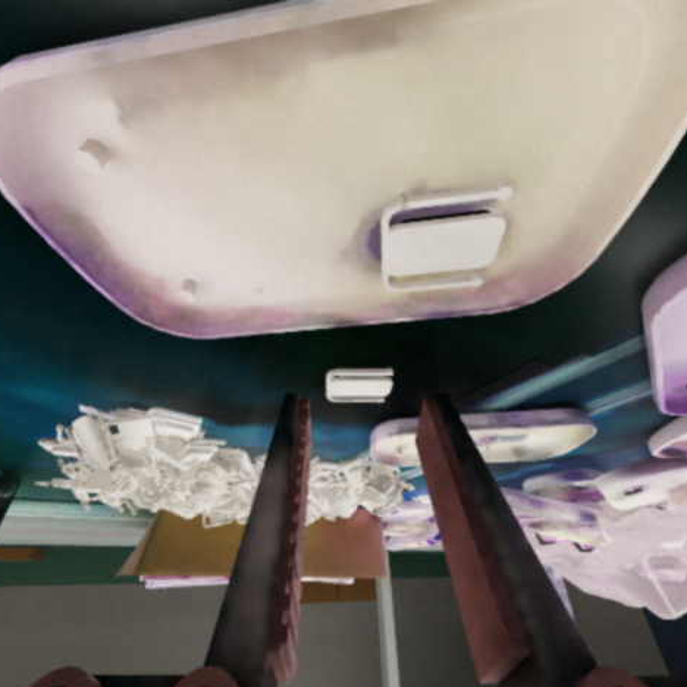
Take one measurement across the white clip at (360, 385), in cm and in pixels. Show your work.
True span ≈ 2.0 cm
Endpoints: (326, 385), (391, 385)
Span in pixels = 391 - 326 = 65 px
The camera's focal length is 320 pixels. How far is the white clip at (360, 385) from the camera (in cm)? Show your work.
Distance = focal length * true span / span in pixels = 320 * 2.0 / 65 = 9.8 cm
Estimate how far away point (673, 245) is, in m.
0.063
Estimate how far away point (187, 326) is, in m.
0.072
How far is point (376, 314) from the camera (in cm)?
6.8
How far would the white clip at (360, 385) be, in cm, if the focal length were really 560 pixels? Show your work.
Distance = focal length * true span / span in pixels = 560 * 2.0 / 65 = 17.2 cm
